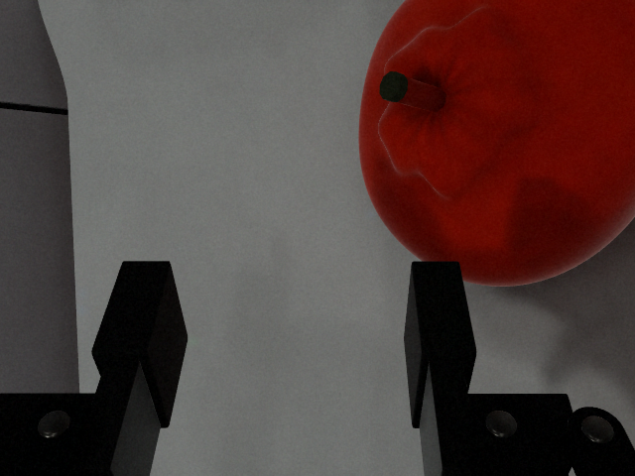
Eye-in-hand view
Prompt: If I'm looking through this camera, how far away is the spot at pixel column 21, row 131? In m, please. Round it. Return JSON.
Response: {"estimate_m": 0.35}

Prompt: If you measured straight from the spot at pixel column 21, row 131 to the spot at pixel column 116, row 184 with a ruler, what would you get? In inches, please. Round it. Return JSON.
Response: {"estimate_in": 3}

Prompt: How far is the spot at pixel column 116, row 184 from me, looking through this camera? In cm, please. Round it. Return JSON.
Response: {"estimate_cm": 32}

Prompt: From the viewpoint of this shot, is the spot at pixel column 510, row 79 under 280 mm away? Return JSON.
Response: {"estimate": true}

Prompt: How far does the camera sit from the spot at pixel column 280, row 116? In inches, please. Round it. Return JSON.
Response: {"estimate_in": 10}

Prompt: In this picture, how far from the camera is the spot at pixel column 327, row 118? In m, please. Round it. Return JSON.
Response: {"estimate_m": 0.24}

